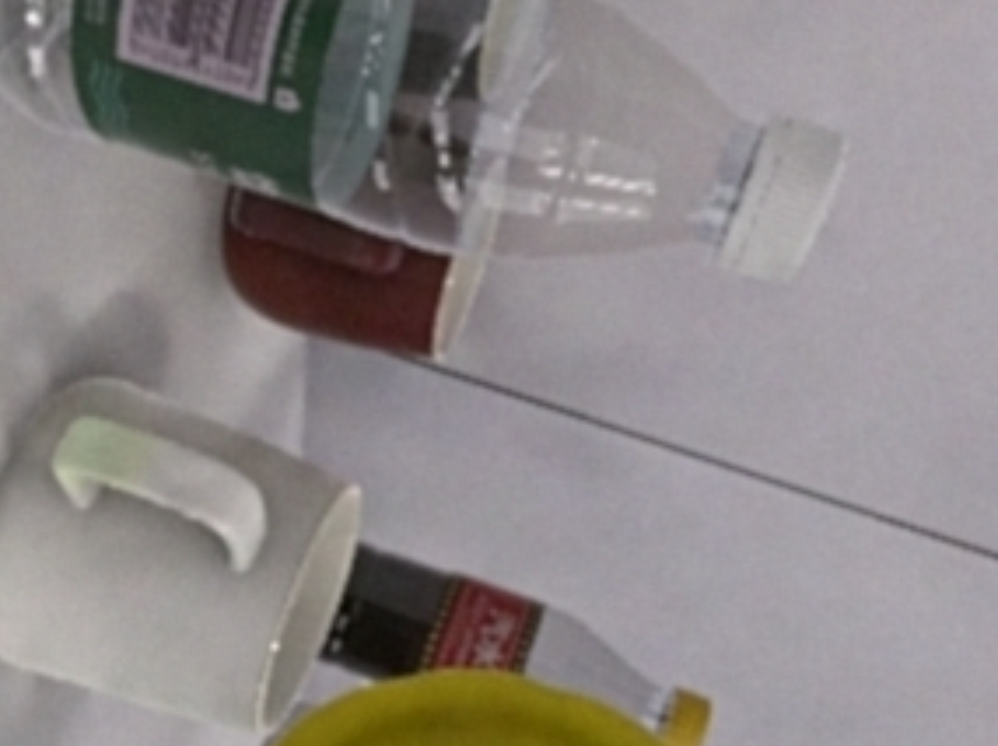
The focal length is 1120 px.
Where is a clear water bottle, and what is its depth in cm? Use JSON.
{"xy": [425, 54], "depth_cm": 20.6}
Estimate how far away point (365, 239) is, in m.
0.36
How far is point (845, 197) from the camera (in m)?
0.43
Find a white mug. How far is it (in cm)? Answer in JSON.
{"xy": [103, 593], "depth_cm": 30.5}
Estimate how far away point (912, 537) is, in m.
0.55
